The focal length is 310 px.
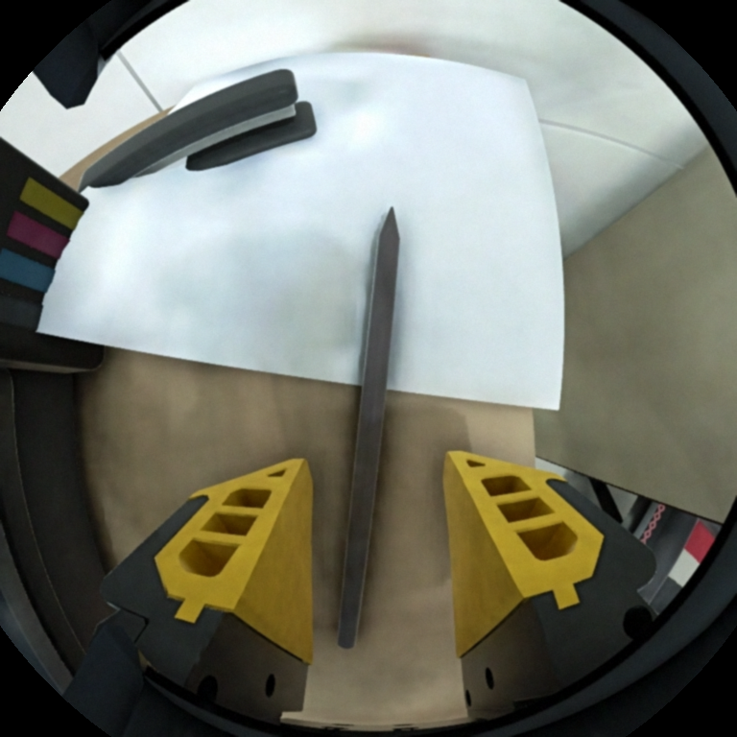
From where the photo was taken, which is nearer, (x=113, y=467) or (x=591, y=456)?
(x=113, y=467)

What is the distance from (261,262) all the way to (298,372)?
0.156 feet

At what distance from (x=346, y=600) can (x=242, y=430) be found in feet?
0.257

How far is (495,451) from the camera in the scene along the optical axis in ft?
0.352

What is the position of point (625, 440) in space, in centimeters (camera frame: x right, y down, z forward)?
(43.3, 12.2, 38.7)

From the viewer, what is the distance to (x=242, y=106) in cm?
8.9

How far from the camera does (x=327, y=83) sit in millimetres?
124

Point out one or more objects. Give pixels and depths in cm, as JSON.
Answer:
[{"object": "dark stick", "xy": [366, 444], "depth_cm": 9.9}, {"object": "black stapler", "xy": [219, 126], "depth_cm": 9.4}]

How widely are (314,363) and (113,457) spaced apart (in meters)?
0.116

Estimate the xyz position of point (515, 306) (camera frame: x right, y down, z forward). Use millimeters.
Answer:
(57, -24, 110)

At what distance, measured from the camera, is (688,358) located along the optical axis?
0.250m

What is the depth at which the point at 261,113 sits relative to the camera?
95 millimetres

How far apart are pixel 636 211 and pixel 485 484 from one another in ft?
1.675

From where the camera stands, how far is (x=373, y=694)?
0.098 m

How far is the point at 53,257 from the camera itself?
0.074 m

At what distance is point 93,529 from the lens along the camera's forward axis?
11.0 cm

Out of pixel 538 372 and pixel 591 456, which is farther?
pixel 591 456
